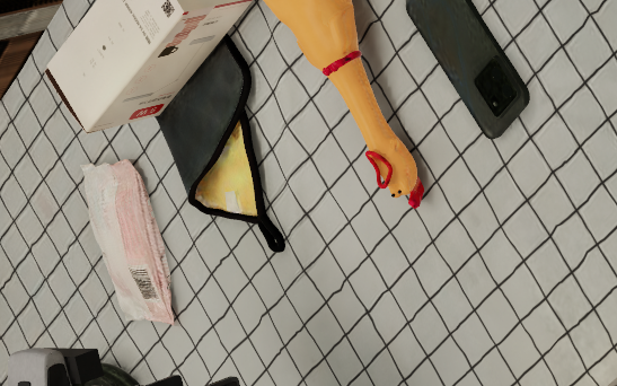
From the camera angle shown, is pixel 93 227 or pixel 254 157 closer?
pixel 254 157

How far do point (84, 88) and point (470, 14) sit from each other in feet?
1.549

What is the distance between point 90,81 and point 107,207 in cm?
24.6

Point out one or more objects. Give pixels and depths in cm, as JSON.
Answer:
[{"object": "white box", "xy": [156, 34], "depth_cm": 290.7}, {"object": "black smartphone", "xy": [465, 50], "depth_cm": 271.6}]

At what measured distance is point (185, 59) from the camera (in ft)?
9.776

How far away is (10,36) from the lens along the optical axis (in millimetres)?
3893

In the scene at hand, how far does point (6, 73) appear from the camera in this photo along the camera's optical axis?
390.9 centimetres

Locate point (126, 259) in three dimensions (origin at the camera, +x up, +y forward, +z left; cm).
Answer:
(-6.9, 319.6, 18.9)

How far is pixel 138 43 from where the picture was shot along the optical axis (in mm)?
2928

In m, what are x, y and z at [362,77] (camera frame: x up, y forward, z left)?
(0.106, 2.808, -0.050)

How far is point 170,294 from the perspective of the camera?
3181 mm

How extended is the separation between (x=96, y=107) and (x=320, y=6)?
308 millimetres

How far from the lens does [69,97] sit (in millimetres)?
3013

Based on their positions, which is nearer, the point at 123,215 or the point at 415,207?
the point at 415,207

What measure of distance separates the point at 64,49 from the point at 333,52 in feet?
1.103

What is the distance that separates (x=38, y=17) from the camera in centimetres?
389.7

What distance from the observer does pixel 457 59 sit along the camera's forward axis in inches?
107.39

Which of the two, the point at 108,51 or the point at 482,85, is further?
the point at 108,51
